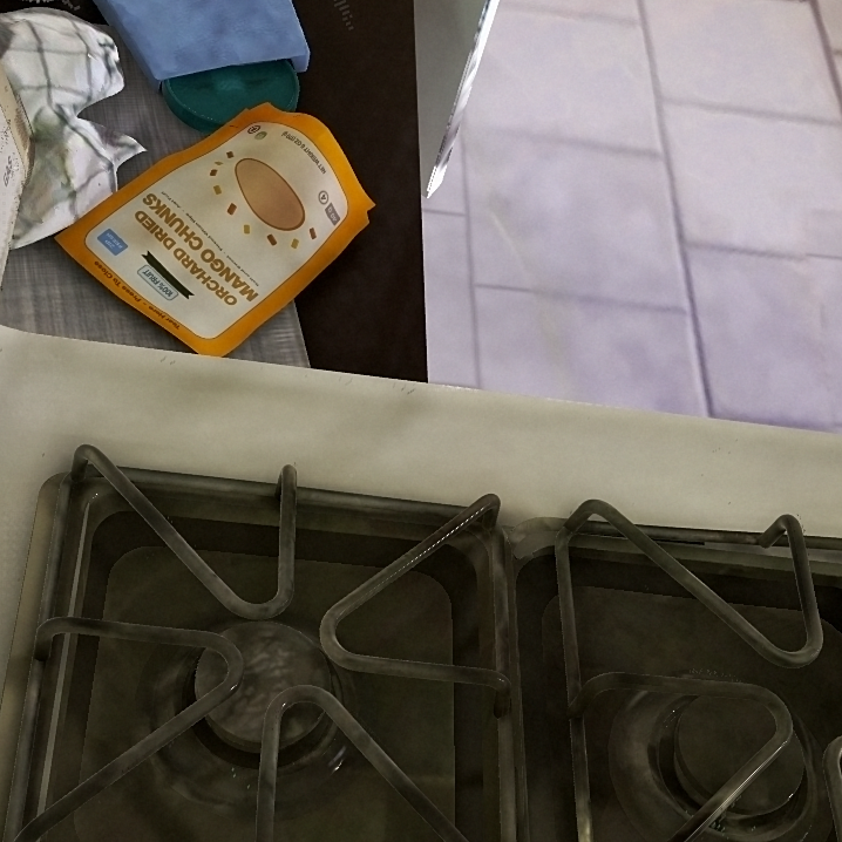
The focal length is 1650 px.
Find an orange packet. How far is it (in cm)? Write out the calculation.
Position in the image: (260, 248)
Edge pixels: (129, 303), (339, 147)
Size in pixels = √((339 - 129)² + (303 - 147)²) = 262 px
Physical size ≈ 18.4 cm
Depth = focal length · physical size / size in pixels = 1650 · 18.4 / 262 = 115.9 cm
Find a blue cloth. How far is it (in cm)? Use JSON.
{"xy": [215, 27], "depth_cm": 125.6}
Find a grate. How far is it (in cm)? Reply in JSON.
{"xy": [579, 524], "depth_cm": 82.2}
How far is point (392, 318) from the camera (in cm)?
113.0
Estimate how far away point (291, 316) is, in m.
1.104
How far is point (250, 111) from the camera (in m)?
1.161
